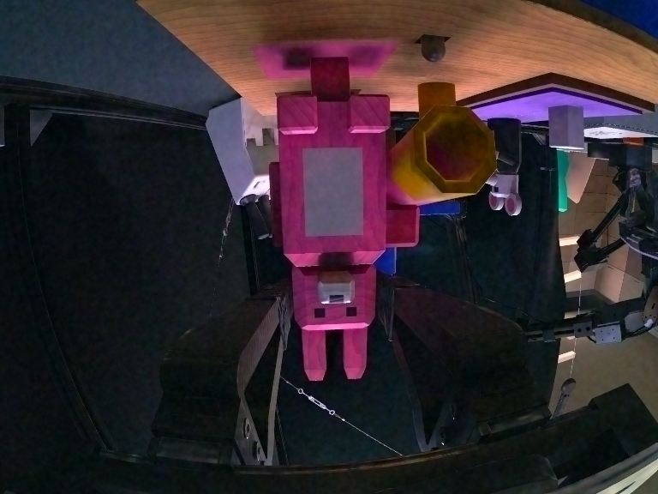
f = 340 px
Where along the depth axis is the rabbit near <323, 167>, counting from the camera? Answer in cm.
11.1 centimetres or so.
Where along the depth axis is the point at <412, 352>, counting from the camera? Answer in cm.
11.5 centimetres or so.
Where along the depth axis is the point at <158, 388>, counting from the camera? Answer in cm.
36.9 centimetres or so.
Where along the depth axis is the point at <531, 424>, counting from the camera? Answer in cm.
5.8 centimetres or so.
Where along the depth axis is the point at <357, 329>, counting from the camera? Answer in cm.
14.1 centimetres or so.
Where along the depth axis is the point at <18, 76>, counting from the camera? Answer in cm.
14.1 centimetres or so.
